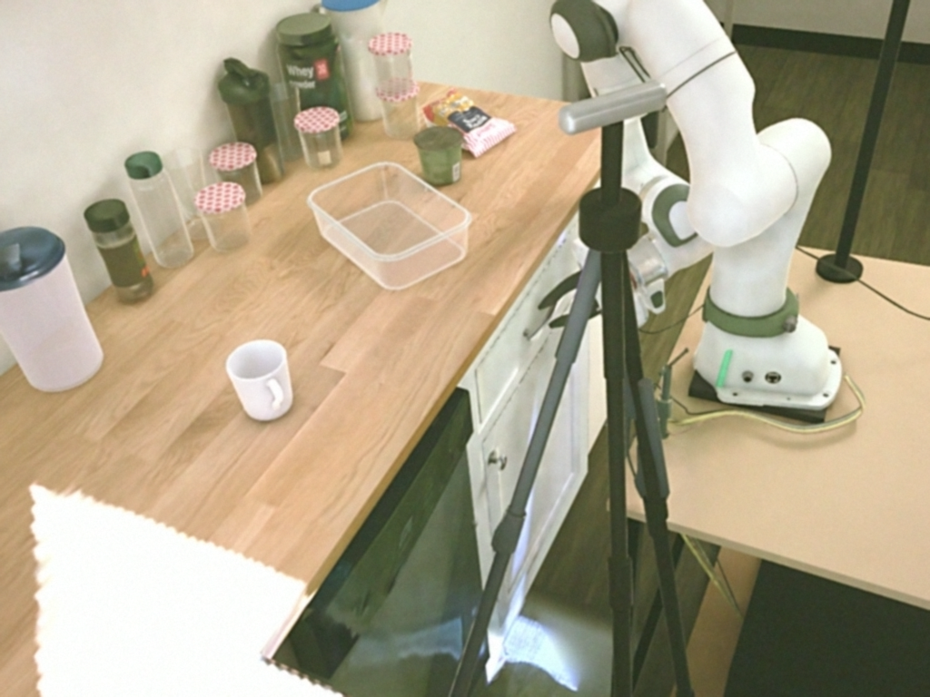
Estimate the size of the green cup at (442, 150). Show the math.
True size ≈ 11.3 cm
Opposite edges: (435, 126), (452, 184)
Size in the image = sqrt((452 - 435)^2 + (184 - 126)^2) = 60 px
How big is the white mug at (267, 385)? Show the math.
True size ≈ 11.1 cm
Opposite edges: (247, 343), (281, 415)
Size in the image = sqrt((281 - 247)^2 + (415 - 343)^2) = 80 px
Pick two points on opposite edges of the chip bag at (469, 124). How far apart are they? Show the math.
True size ≈ 15.5 cm
Opposite edges: (433, 102), (497, 142)
Size in the image = sqrt((497 - 433)^2 + (142 - 102)^2) = 75 px
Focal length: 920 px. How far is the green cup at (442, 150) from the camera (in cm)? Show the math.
Distance from the camera = focal length * true size / size in the image = 920 * 11.3 / 60 = 173.3 cm
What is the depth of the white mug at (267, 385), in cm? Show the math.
Distance from the camera = focal length * true size / size in the image = 920 * 11.1 / 80 = 127.7 cm
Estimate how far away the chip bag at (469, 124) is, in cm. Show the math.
Distance from the camera = focal length * true size / size in the image = 920 * 15.5 / 75 = 190.1 cm
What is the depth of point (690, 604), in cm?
205.9
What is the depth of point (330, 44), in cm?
177.1
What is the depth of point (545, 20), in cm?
302.5
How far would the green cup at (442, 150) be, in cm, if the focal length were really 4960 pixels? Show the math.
Distance from the camera = focal length * true size / size in the image = 4960 * 11.3 / 60 = 934.1 cm
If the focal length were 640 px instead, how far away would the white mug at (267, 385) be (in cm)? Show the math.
Distance from the camera = focal length * true size / size in the image = 640 * 11.1 / 80 = 88.8 cm
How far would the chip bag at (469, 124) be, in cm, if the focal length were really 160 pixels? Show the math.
Distance from the camera = focal length * true size / size in the image = 160 * 15.5 / 75 = 33.1 cm
